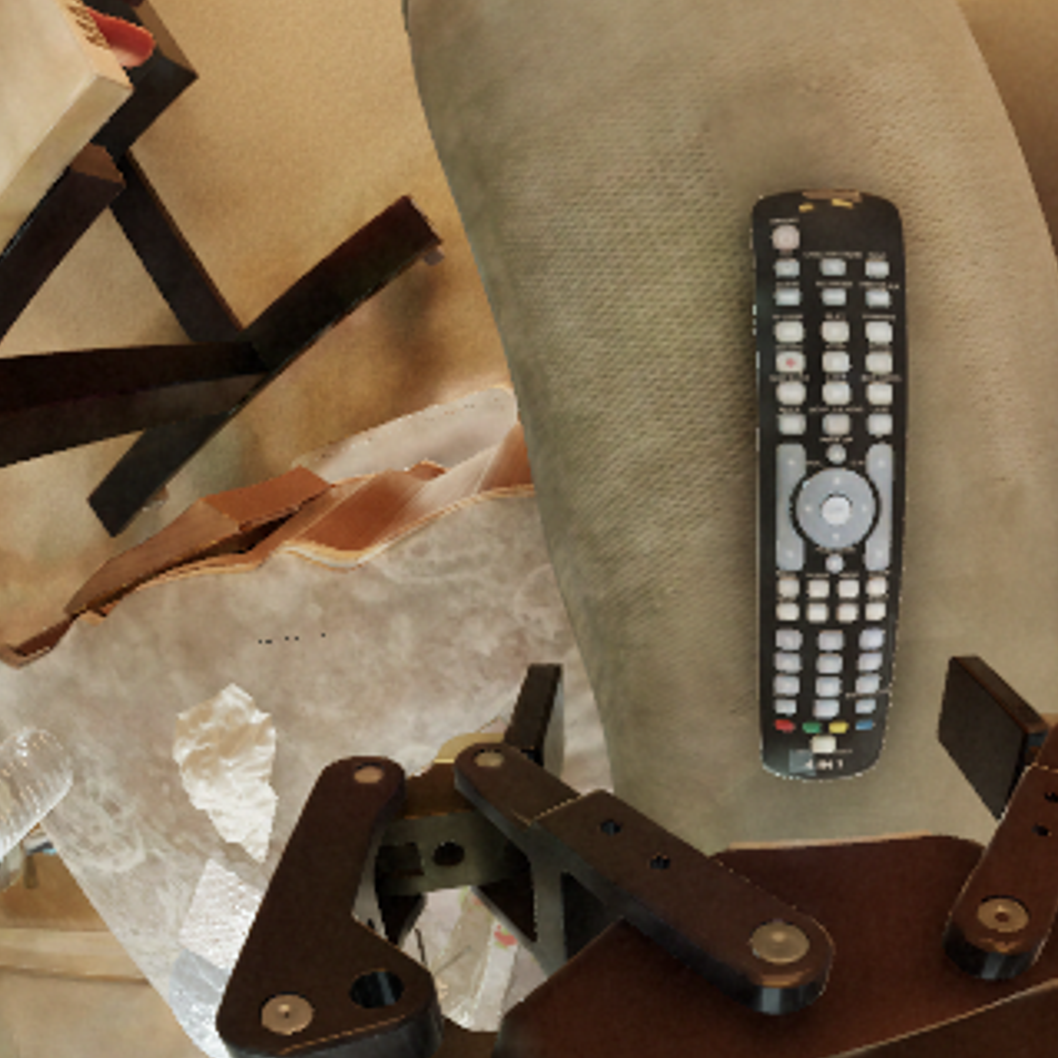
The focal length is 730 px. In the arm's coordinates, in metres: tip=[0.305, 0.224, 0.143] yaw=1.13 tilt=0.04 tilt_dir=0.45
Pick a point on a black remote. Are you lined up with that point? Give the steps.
Black remote: at (807, 283)
Where the gripper would land: (700, 555)
Error right in the image ~ 0.027 m
Error up in the image ~ 0.096 m
Image right, in the arm's axes = (cos(yaw), sin(yaw)) = (cos(1.13), sin(1.13)) = (0.427, 0.904)
Image up, in the arm's axes = (-sin(yaw), cos(yaw)) = (-0.904, 0.427)
Move = error right * image right + error up * image up = 0.027 * (0.427, 0.904) + 0.096 * (-0.904, 0.427) = (-0.075, 0.065) m
New position = tip + move = (0.305, 0.224) + (-0.075, 0.065) = (0.230, 0.289) m
Distance to move = sqrt((-0.075)**2 + 0.065**2) = 0.099 m
Lined up (within 0.02 m)? 0.099 >= 0.02, so no
